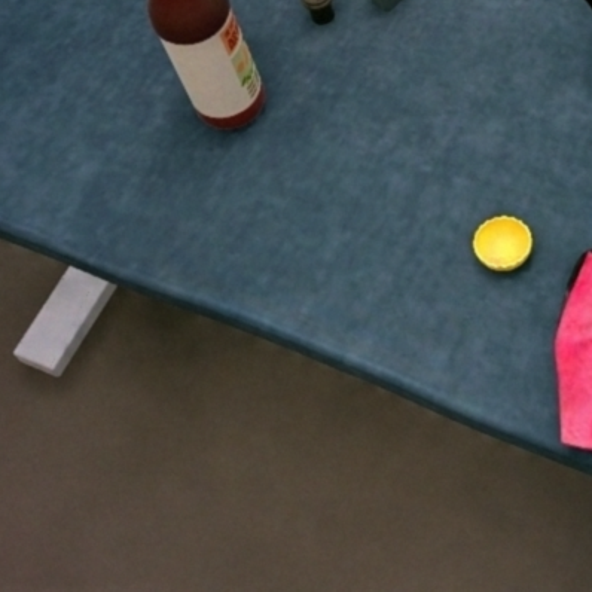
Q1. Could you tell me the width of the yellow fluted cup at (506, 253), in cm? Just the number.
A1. 4.6

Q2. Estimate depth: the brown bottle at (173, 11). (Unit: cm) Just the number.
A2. 112.0

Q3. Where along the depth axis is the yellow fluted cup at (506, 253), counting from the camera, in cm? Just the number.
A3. 116.1

